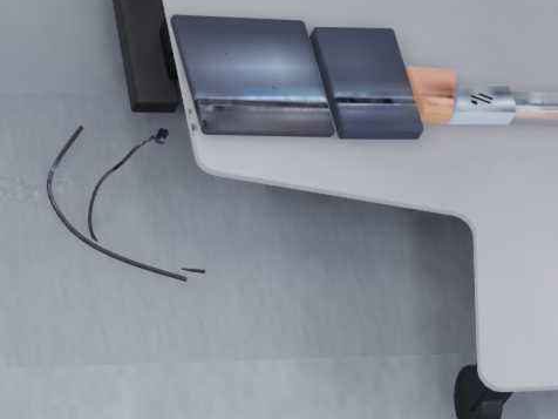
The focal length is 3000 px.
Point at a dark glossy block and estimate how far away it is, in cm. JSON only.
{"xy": [271, 68], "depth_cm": 432.1}
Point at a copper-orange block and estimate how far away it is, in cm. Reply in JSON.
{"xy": [433, 89], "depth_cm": 438.2}
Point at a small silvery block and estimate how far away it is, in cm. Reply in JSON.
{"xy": [475, 101], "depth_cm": 439.5}
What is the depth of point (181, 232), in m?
4.350
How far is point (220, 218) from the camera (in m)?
4.389
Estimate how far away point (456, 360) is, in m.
4.399
